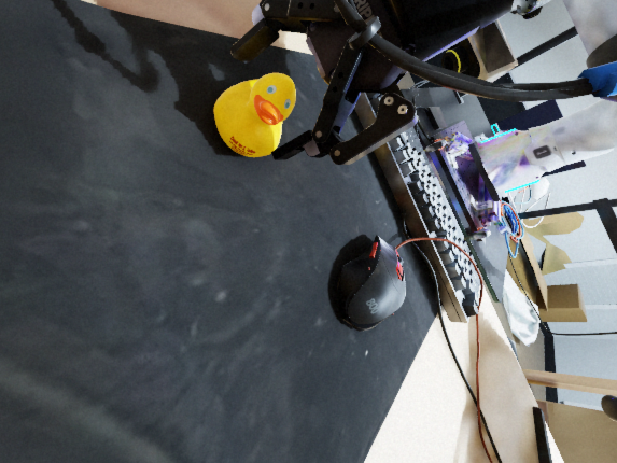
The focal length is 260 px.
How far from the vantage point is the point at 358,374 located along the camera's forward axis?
0.861 feet

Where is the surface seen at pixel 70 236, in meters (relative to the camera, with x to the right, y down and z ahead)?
(-0.114, 0.002, 0.117)

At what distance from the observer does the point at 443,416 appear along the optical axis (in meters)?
0.353

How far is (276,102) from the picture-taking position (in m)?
0.177

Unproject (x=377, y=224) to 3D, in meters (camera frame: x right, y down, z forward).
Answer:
(0.086, -0.012, 0.350)

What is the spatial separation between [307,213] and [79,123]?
18.7 centimetres

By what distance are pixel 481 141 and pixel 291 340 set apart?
79.0cm

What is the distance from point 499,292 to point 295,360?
2.434 ft

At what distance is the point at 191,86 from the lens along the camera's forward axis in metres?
0.200

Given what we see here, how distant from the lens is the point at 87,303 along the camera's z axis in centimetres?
11.8

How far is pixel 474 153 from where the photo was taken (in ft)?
2.393

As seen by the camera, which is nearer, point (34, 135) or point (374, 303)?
point (34, 135)

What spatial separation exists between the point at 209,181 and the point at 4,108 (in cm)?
11.1

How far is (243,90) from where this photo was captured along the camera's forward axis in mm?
206

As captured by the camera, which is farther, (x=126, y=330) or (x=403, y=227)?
(x=403, y=227)

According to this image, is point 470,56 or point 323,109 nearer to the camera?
point 323,109

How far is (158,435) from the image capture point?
0.129m
